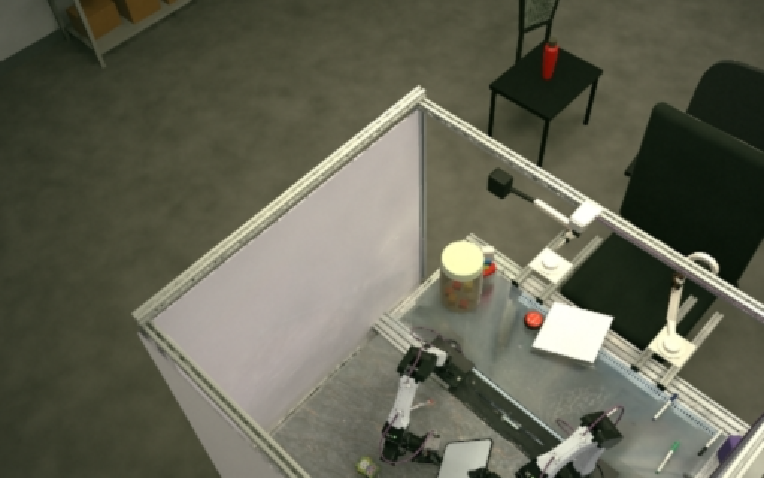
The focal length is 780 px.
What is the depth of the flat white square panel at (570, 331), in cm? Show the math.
Physical span ≈ 22.3 cm
Edge pixels: (543, 324), (602, 340)
Apparent span = sqrt((602 - 543)^2 + (340 - 324)^2) = 61 px
Distance = focal length * physical span / apparent span = 780 * 22.3 / 61 = 285.1 cm
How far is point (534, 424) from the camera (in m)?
2.705
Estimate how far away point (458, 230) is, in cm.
418.6
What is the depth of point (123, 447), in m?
3.527
